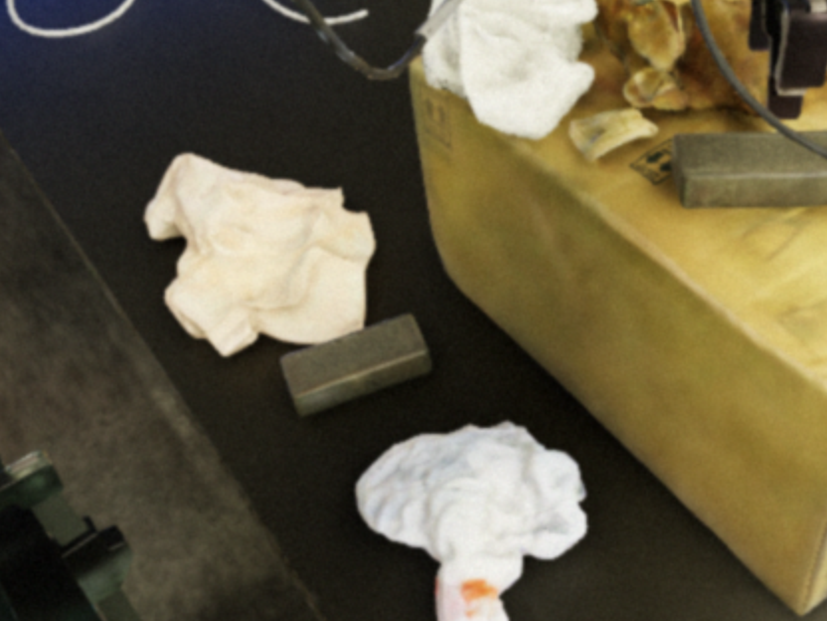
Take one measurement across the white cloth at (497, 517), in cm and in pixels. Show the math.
Real size ≈ 12.9 cm
Opposite edges: (434, 559), (578, 465)
Apparent size = sqrt((578 - 434)^2 + (559 - 465)^2) = 172 px
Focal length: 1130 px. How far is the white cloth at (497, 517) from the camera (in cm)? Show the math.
Distance from the camera = focal length * real size / apparent size = 1130 * 12.9 / 172 = 84.8 cm
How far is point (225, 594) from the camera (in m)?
1.64
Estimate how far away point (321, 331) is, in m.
1.04
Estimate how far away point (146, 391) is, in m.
1.90
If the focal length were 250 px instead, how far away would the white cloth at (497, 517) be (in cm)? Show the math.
Distance from the camera = focal length * real size / apparent size = 250 * 12.9 / 172 = 18.8 cm
